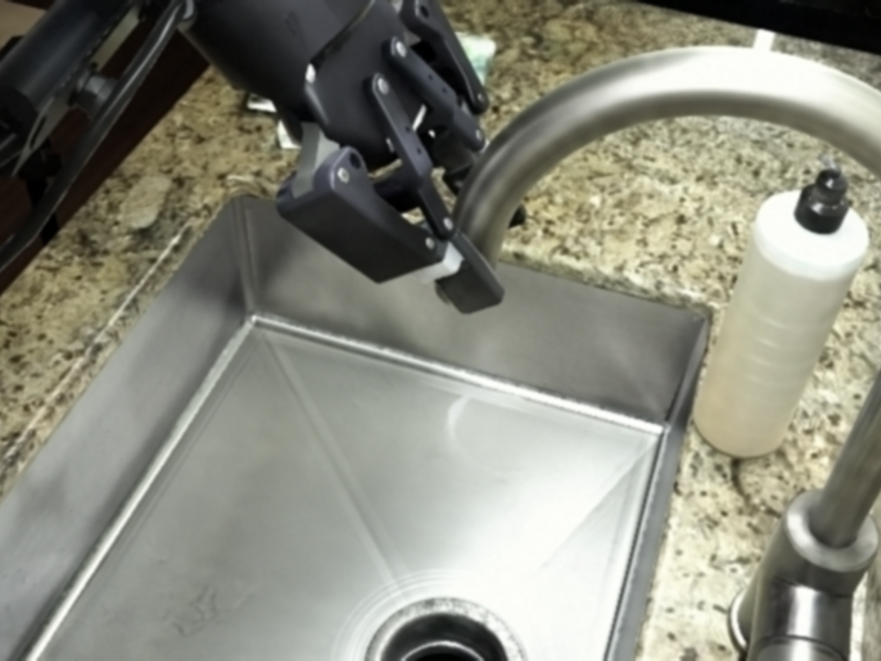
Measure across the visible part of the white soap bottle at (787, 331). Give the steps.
Actual size ≈ 5.9 cm
Endpoints: (726, 311), (825, 344)
Apparent size = √((825 − 726)² + (344 − 311)²) = 104 px
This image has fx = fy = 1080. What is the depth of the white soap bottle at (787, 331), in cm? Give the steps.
Distance = focal length × actual size ÷ apparent size = 1080 × 5.9 ÷ 104 = 61.3 cm
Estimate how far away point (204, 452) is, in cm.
86.8
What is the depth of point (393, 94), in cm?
40.1
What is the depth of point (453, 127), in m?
0.44
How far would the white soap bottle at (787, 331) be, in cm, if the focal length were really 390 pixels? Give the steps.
Distance = focal length × actual size ÷ apparent size = 390 × 5.9 ÷ 104 = 22.1 cm
